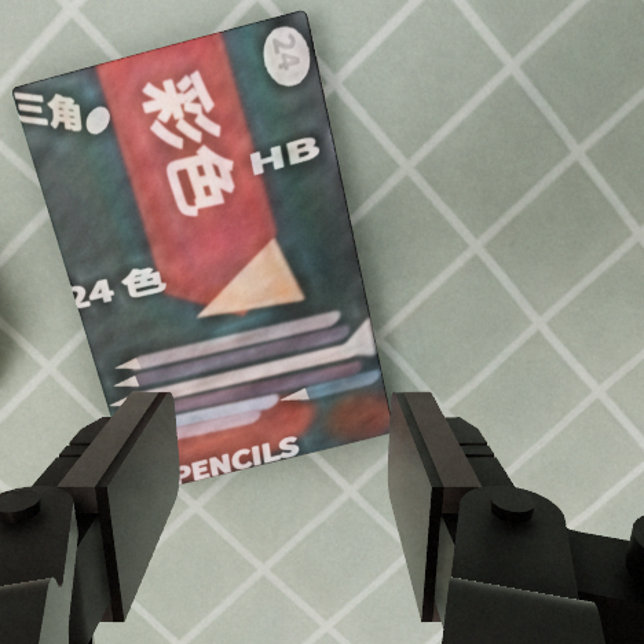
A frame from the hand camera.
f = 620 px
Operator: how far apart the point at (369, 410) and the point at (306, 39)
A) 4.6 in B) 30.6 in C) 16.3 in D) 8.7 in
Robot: A
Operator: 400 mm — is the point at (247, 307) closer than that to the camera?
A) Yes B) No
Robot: A
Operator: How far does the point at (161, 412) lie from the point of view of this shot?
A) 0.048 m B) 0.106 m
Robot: B
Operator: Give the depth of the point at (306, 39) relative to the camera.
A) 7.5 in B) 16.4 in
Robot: A
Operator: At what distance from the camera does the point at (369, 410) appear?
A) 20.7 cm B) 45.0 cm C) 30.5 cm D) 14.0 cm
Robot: A
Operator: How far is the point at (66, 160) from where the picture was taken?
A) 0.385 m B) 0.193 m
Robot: B
